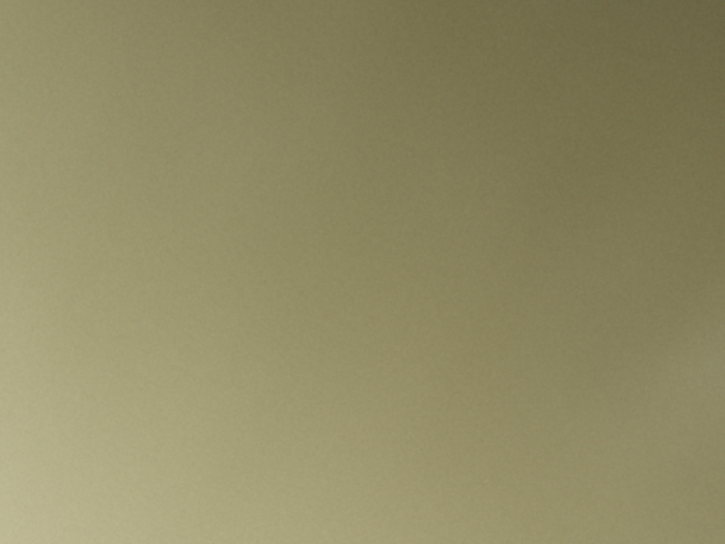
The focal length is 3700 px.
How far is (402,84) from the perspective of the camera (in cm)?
271.4

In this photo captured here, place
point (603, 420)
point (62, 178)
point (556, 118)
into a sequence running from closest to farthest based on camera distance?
point (556, 118), point (603, 420), point (62, 178)

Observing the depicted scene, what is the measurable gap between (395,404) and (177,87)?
31.3 cm

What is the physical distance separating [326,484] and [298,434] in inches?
2.07

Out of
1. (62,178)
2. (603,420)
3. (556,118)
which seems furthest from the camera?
(62,178)

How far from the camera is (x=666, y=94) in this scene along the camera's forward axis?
8.369 feet

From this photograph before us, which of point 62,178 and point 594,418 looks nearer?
point 594,418

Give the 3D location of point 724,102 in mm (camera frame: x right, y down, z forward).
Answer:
(247, -115, 2522)

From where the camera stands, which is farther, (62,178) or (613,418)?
(62,178)

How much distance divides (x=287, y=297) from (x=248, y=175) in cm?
12.0

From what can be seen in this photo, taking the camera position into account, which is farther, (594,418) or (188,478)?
(188,478)

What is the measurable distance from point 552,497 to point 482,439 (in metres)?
0.071

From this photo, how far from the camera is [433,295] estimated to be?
2.843 meters

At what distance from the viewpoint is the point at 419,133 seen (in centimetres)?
273.6

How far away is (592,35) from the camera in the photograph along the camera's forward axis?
100.80 inches

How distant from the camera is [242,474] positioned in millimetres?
3149

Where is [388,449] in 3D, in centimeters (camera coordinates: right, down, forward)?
(2.1, 14.4, 300.0)

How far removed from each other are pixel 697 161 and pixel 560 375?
0.293m

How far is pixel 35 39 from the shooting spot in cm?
295.2

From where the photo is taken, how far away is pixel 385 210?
281.5 centimetres

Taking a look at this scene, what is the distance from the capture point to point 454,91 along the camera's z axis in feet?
8.805

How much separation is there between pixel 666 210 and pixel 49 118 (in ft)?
2.005

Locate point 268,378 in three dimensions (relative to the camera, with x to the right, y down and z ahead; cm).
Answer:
(-7.8, 8.7, 304.1)
